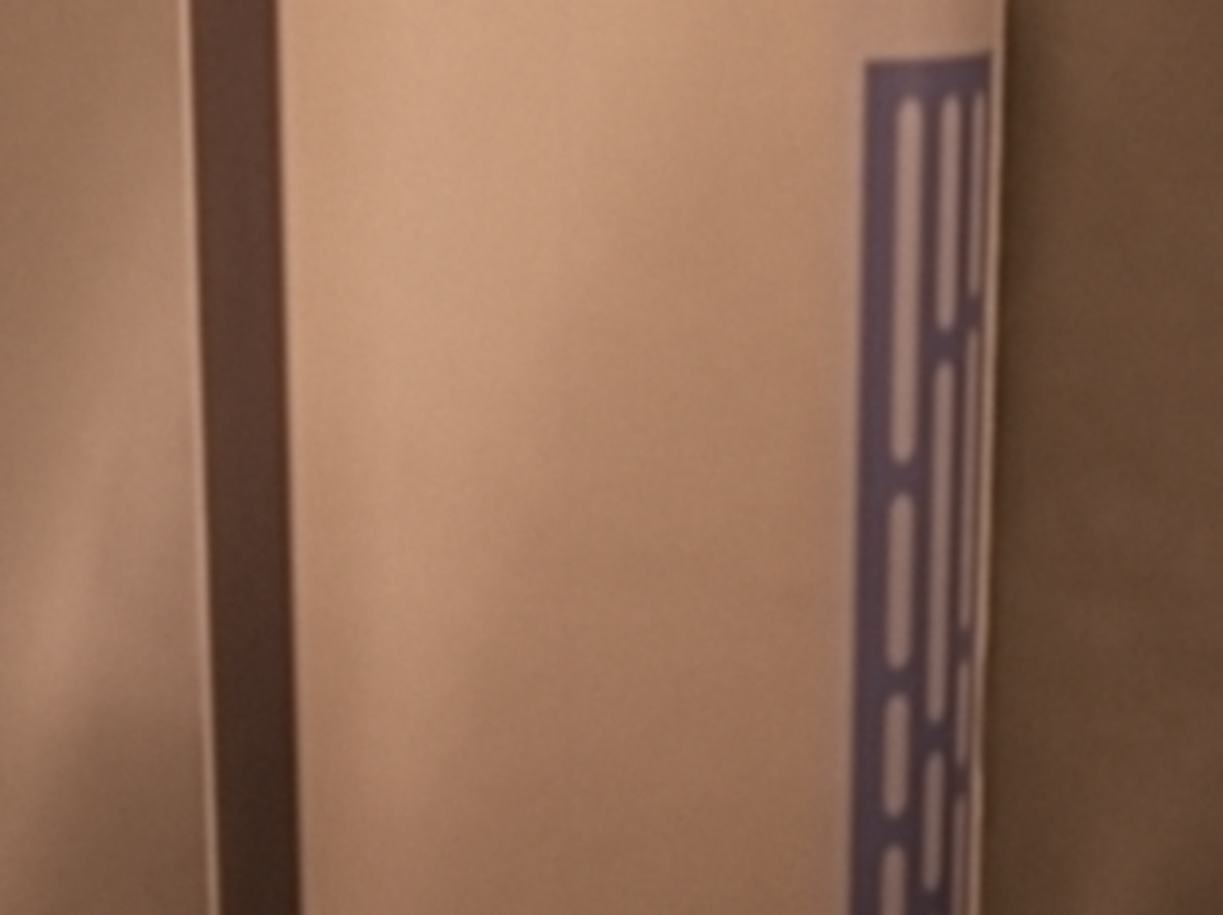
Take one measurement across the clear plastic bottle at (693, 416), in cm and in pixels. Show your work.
True size ≈ 5.5 cm
Endpoints: (195, 416), (991, 416)
Size in the image = 991 - 195 = 796 px
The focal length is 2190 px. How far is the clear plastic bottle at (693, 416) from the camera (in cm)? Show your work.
Distance = focal length * true size / size in the image = 2190 * 5.5 / 796 = 15.1 cm
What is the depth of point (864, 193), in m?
0.143
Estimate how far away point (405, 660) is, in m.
0.150
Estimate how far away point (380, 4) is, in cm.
14.2
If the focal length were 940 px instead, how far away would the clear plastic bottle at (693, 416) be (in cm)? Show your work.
Distance = focal length * true size / size in the image = 940 * 5.5 / 796 = 6.5 cm
